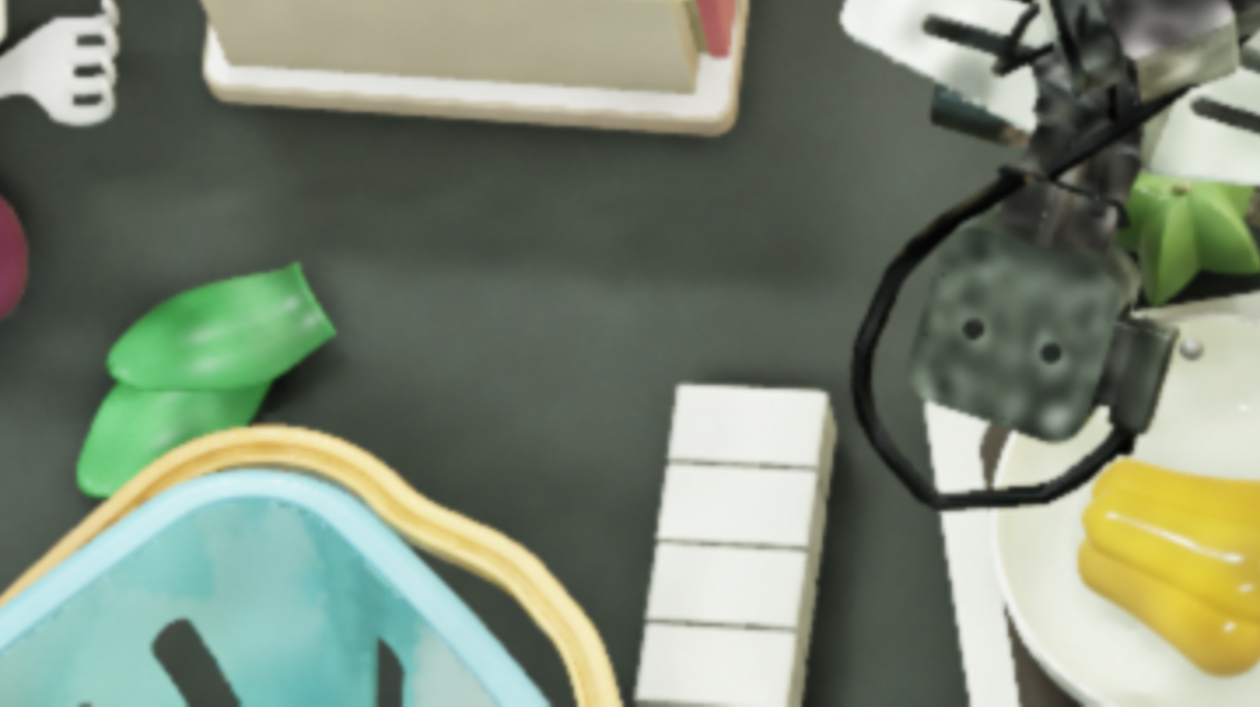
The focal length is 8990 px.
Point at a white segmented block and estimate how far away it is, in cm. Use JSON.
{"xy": [680, 575], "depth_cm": 236.6}
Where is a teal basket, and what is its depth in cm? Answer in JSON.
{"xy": [260, 502], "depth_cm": 228.3}
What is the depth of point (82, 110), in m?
2.362
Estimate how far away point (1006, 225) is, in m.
2.226
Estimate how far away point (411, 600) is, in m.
2.266
